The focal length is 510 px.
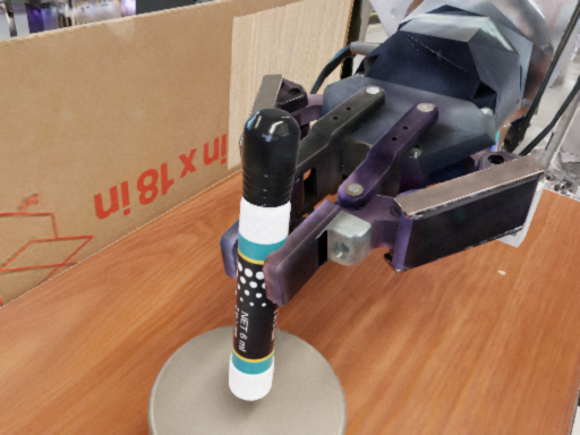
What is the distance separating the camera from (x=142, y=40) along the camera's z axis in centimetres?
36.9

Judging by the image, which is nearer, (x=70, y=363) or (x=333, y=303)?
(x=70, y=363)

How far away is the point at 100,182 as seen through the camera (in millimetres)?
391

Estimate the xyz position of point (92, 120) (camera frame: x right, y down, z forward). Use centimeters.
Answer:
(-14.0, -6.8, 36.2)

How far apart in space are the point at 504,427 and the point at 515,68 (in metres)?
0.216

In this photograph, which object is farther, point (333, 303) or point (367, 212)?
point (333, 303)

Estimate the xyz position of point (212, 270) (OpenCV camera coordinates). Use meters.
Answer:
(-0.061, 0.041, 0.403)

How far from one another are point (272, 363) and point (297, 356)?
0.051m

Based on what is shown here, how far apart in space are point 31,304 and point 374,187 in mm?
276

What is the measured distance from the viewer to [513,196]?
189 mm

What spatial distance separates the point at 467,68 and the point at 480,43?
1.3 cm

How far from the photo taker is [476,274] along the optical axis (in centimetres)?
43.7

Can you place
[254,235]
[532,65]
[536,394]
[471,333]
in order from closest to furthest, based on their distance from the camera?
[254,235] → [532,65] → [536,394] → [471,333]

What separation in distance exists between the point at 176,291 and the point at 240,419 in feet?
0.560

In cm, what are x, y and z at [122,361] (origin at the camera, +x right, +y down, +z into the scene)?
(-10.5, 9.1, 32.3)

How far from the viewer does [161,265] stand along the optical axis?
1.313 feet

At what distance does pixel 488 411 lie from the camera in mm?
325

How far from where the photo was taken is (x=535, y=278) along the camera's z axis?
0.443m

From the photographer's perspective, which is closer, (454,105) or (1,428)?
(454,105)

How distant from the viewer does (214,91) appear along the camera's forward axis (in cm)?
46.2

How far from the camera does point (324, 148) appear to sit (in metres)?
0.206

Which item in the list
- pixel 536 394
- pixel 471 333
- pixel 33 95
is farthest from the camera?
pixel 471 333

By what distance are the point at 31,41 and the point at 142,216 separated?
0.180 metres
